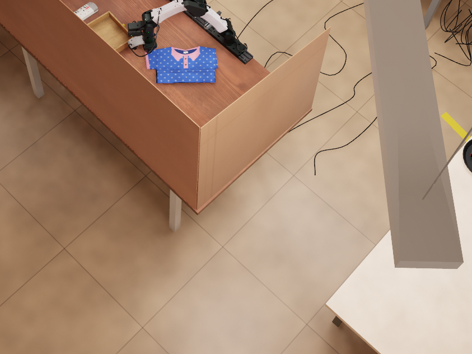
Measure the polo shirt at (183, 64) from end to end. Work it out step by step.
Actual size: about 36.2 cm
Edge pixels: (146, 65), (217, 64)
Apparent size = sqrt((217 - 146)^2 + (65 - 64)^2) = 71 px
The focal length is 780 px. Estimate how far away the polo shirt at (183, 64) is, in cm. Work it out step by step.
Depth = focal length * actual size / apparent size = 780 * 36.2 / 71 = 397.7 cm
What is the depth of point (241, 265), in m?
4.214
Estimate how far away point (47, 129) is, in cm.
455.6
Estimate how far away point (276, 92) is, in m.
3.318
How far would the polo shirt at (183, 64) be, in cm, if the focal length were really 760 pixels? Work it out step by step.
Depth = focal length * actual size / apparent size = 760 * 36.2 / 71 = 387.5 cm
